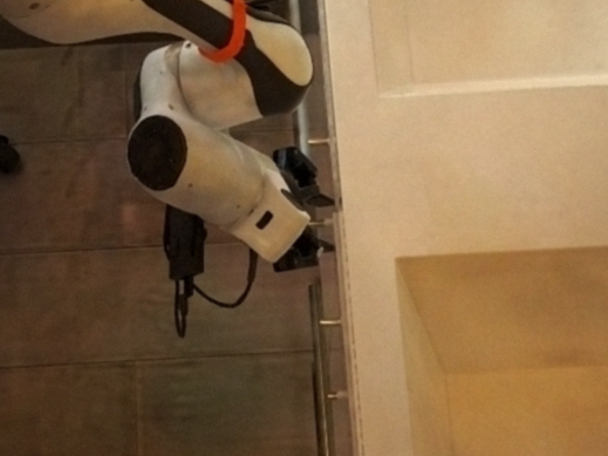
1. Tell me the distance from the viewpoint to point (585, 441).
188 centimeters
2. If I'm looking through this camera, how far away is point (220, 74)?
169 centimeters
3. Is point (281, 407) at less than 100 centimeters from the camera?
Nope
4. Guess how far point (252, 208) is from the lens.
177 centimeters
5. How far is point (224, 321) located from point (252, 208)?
101 centimeters
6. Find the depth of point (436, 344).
189 centimeters
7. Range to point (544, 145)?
189 centimeters
